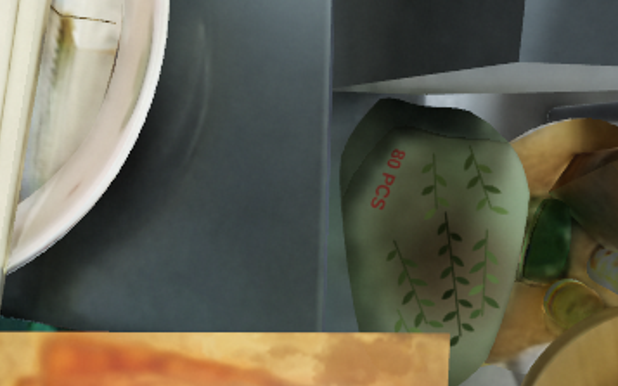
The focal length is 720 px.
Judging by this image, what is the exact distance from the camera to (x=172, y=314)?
0.237 m

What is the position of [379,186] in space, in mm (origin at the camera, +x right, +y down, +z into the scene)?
(55, -5, 584)

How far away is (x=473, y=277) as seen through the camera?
678mm

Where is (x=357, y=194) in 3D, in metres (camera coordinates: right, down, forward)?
(0.038, 0.002, 0.593)

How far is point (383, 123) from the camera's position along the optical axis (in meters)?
0.658

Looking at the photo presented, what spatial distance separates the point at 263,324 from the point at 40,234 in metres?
0.088

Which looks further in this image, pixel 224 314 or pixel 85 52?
pixel 224 314

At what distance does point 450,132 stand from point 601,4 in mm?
409

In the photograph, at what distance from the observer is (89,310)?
0.771 feet

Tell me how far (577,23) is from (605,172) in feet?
1.365

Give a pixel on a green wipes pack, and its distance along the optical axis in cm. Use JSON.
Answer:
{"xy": [414, 270], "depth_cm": 65.3}

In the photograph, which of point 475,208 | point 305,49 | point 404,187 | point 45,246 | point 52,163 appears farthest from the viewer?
point 475,208

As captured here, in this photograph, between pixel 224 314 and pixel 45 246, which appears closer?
pixel 45 246

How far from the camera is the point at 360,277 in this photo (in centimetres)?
62.9

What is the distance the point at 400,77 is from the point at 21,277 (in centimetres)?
26.0

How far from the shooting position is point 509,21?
0.247m

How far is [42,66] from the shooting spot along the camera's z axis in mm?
190

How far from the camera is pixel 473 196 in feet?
2.103
